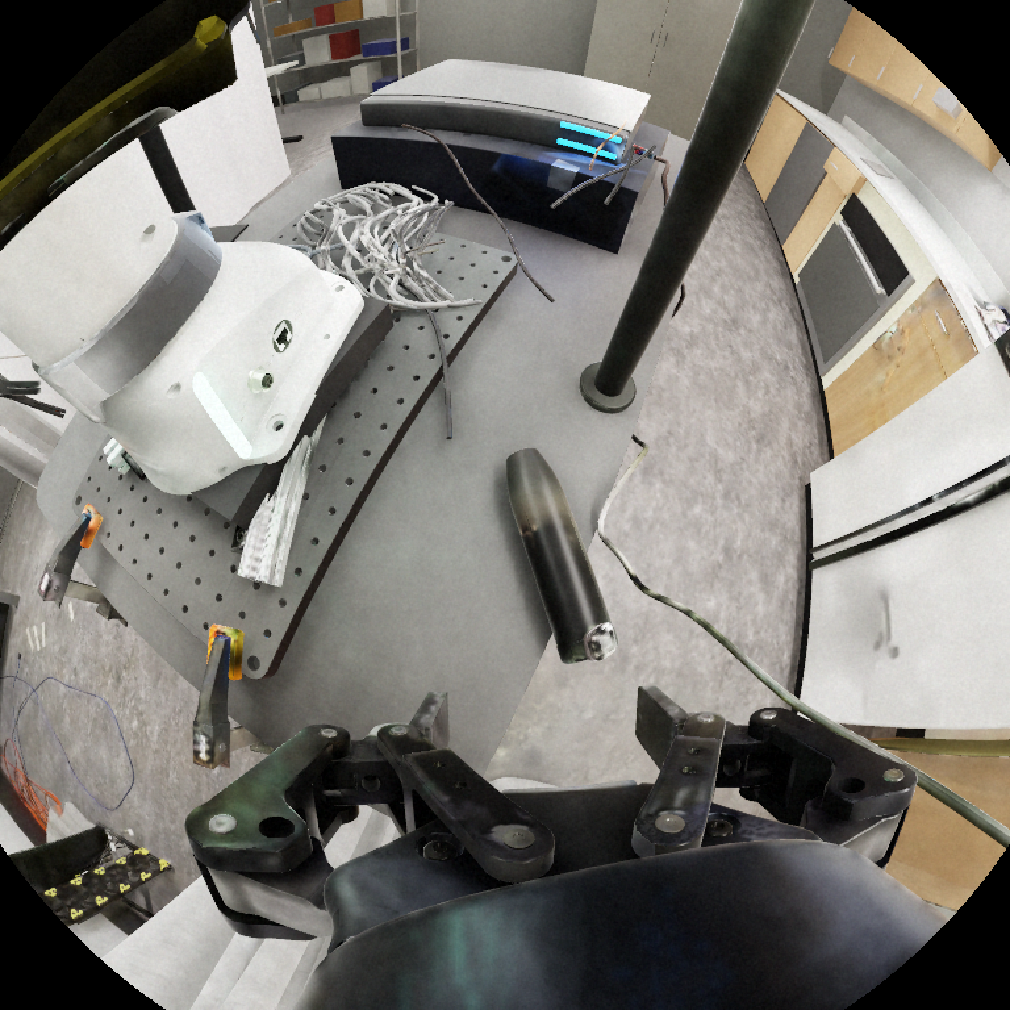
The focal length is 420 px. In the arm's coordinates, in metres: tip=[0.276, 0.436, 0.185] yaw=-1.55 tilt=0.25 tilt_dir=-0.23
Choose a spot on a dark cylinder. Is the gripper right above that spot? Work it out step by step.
Dark cylinder: pixel (592, 624)
Spot straight below the gripper: (513, 684)
Gap right in the picture ~ 0.046 m
Gap up in the picture ~ 0.040 m
Picture right, in the arm's axes = (cos(yaw), sin(yaw)) = (cos(-1.55), sin(-1.55)) = (0.021, -1.000)
Picture up, in the arm's axes = (-sin(yaw), cos(yaw)) = (1.000, 0.021)
Move = gap right * picture right + gap up * picture up = 0.046 * (0.021, -1.000) + 0.040 * (1.000, 0.021) = (0.041, -0.045) m
Target = tip + move = (0.276, 0.436) + (0.041, -0.045) = (0.317, 0.391) m
Length of the move = sqrt(0.041**2 + (-0.045)**2) = 0.061 m
Lined up (within 0.02 m)? 0.061 >= 0.02, so no
